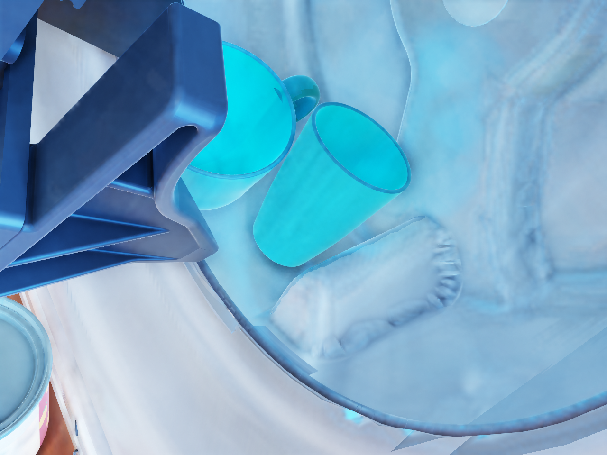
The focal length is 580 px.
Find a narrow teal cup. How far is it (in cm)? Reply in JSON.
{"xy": [356, 167], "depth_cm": 21.1}
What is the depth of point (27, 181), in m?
0.119
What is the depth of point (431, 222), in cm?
20.8
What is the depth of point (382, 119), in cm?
24.1
